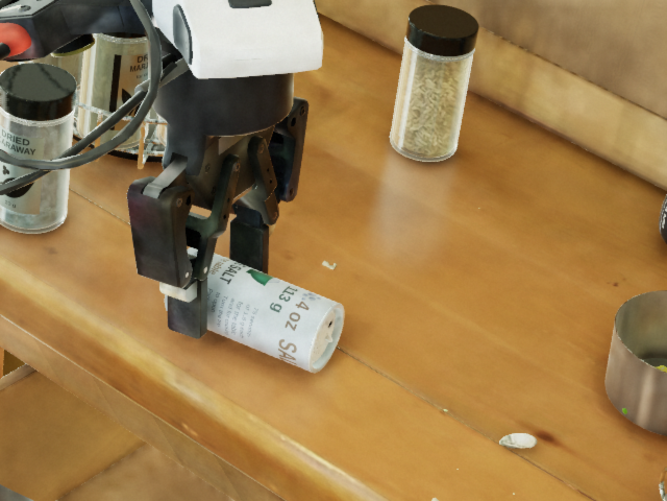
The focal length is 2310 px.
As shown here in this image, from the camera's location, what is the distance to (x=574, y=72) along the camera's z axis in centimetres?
147.6

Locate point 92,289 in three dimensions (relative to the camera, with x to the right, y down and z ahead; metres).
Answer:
(-0.135, 0.022, 1.292)

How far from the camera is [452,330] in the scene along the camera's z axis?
1303mm

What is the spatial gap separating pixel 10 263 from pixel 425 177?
10.94 inches

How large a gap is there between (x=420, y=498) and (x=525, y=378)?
12.8 cm

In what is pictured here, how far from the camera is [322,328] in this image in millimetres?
1242

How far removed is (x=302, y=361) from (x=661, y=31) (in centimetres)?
35.0

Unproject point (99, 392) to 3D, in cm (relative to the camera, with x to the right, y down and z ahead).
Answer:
(-13.9, 8.5, 137.5)

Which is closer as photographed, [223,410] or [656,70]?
[223,410]

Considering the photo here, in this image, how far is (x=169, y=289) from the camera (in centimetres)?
121.9

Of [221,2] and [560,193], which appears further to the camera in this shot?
[560,193]

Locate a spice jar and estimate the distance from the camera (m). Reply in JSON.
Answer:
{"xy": [413, 124], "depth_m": 1.436}

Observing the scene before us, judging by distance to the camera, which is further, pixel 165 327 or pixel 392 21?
pixel 392 21

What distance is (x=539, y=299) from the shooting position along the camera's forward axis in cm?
134.0

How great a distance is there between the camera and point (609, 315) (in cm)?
133.5

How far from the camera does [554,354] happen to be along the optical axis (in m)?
1.30

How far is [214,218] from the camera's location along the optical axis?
120.7 cm

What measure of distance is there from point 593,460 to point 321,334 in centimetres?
16.0
